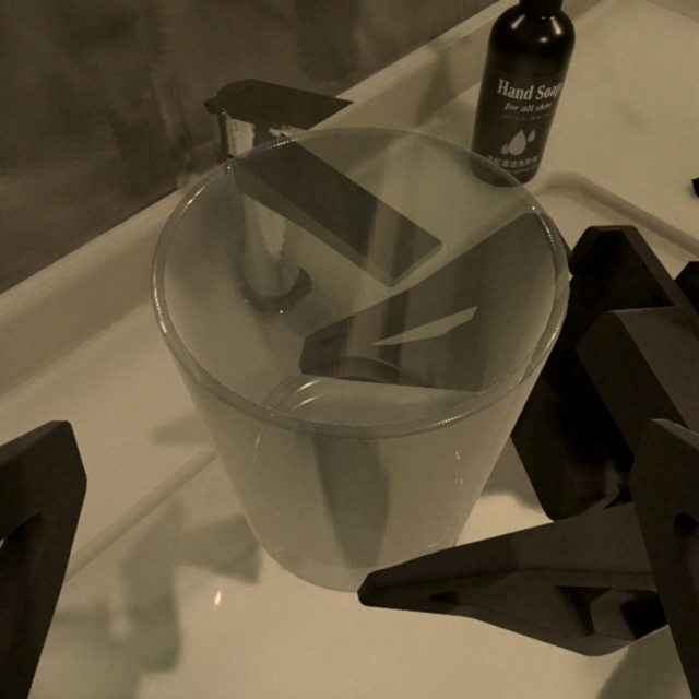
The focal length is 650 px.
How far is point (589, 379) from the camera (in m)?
0.213
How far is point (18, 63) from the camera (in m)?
0.322
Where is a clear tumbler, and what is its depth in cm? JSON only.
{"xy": [340, 260], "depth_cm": 15.1}
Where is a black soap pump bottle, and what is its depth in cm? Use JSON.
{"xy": [508, 126], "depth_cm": 48.6}
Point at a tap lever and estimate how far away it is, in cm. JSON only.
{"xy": [270, 96], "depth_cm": 33.6}
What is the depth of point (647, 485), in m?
0.103
